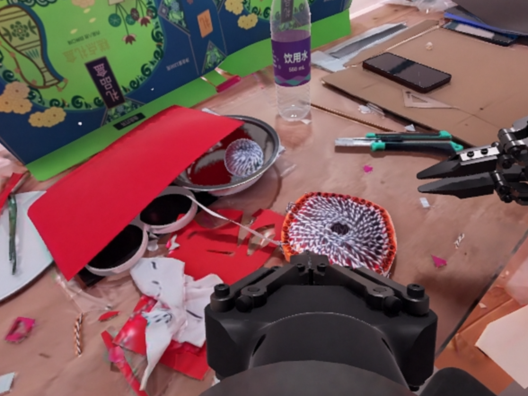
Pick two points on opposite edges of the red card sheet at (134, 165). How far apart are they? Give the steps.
Physical span ~ 29.6 cm
Endpoints: (46, 245), (197, 109)
Apparent span = sqrt((197 - 46)**2 + (245 - 109)**2) = 203 px
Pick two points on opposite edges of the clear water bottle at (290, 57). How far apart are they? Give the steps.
Physical span ~ 6.0 cm
Endpoints: (272, 57), (310, 57)
Apparent span = 310 - 272 = 38 px
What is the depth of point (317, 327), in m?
0.089
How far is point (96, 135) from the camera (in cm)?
55.7
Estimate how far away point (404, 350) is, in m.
0.107
